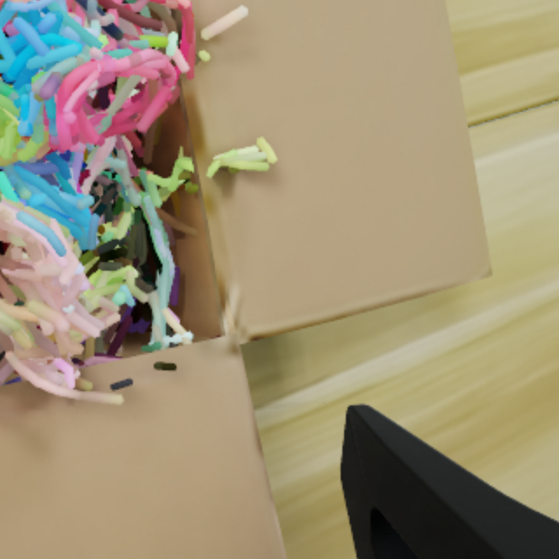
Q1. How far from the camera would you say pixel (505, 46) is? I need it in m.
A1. 0.802 m

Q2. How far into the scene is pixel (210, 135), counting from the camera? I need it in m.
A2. 0.413 m

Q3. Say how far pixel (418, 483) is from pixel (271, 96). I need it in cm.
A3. 37.2 cm

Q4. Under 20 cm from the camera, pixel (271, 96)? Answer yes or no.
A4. No

